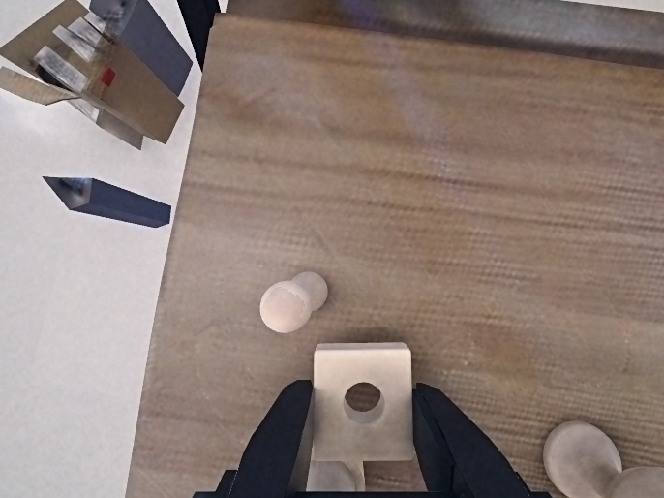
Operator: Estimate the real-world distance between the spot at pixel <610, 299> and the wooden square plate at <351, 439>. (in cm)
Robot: Approximately 18.1 centimeters.
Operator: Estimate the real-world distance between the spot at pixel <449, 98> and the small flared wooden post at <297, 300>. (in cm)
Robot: Approximately 16.8 centimeters.
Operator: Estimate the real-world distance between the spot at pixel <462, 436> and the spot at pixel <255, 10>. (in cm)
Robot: Approximately 27.1 centimeters.
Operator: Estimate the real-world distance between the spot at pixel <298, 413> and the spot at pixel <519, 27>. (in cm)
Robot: Approximately 27.6 centimeters.
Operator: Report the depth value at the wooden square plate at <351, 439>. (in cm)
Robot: Approximately 9.1 centimeters.
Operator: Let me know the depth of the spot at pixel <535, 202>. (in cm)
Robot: Approximately 13.5 centimeters.
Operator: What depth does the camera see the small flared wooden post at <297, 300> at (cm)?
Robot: Approximately 8.0 centimeters.
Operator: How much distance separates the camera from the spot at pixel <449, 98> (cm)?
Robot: Approximately 14.4 centimeters.
